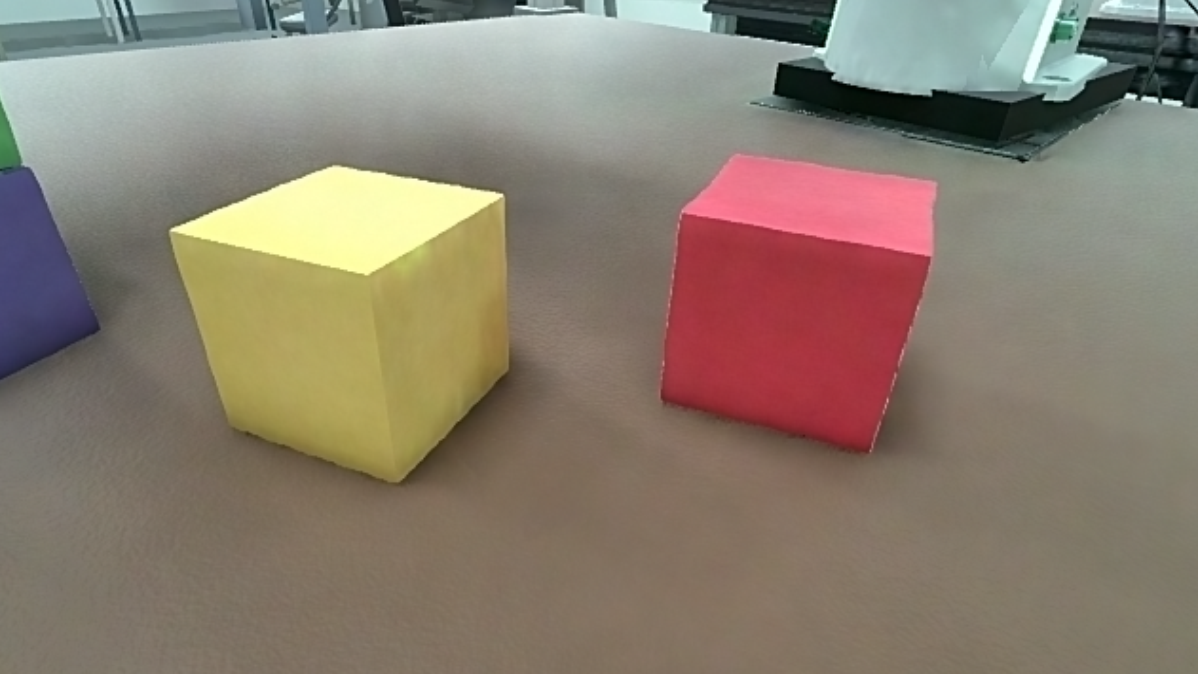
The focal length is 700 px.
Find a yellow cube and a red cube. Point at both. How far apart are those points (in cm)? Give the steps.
Yellow cube: at (378, 276), depth ≈ 15.1 cm
Red cube: at (842, 287), depth ≈ 17.0 cm
Gap in the image plane ≈ 10.7 cm
Depth gap = 17.0 − 15.1 = 1.9 cm
Straight-line distance = √(gap in the image plane² + depth gap²) = √(10.7² + 1.9²) = 10.9 cm
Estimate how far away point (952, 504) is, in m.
0.176
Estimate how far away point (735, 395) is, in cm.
19.9
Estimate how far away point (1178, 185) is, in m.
0.382
